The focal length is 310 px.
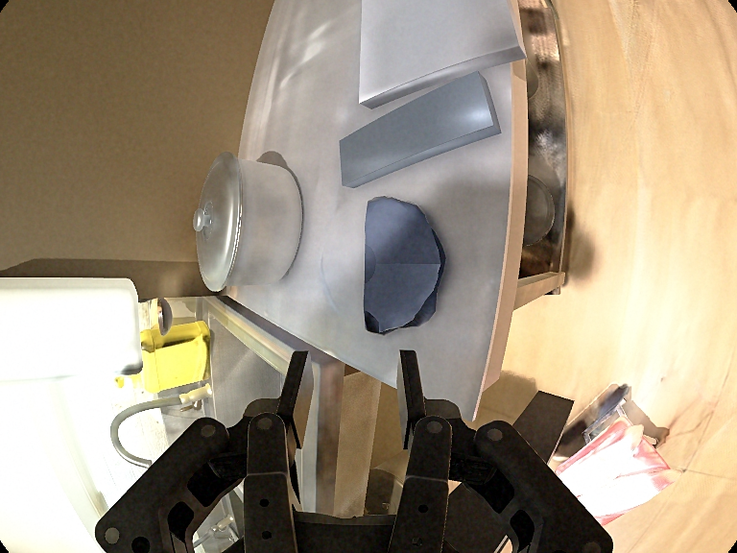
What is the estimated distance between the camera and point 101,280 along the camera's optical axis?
365 mm

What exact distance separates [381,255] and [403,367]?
6.12 inches

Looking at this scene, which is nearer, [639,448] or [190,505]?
[190,505]

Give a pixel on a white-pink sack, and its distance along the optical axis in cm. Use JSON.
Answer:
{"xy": [592, 478], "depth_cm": 51.4}

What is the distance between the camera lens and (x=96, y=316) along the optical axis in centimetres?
31.0

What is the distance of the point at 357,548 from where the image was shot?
54mm

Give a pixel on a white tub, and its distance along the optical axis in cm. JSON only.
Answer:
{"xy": [71, 316], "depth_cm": 28.1}

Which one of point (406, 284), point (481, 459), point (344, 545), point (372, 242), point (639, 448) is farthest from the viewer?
point (639, 448)

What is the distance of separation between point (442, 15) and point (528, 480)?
12.28 inches

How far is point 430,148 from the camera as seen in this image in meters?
0.22

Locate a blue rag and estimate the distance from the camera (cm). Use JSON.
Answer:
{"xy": [401, 255], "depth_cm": 24.4}

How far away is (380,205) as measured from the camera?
0.27 m

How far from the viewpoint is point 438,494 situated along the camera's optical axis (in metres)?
0.06

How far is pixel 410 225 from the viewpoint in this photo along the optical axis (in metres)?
0.24

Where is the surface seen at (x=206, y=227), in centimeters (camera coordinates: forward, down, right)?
(36.2, -6.4, -20.8)

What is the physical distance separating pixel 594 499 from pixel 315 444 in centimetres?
73.5

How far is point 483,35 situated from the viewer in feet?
0.58

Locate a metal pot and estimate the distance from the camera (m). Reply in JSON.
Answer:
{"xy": [265, 224], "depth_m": 0.326}

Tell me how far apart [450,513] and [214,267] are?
1.684 feet

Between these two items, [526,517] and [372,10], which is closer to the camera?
[526,517]

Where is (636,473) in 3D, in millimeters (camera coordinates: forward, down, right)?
(450, 482, 655)

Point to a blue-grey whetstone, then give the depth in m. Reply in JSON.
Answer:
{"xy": [434, 115], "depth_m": 0.217}
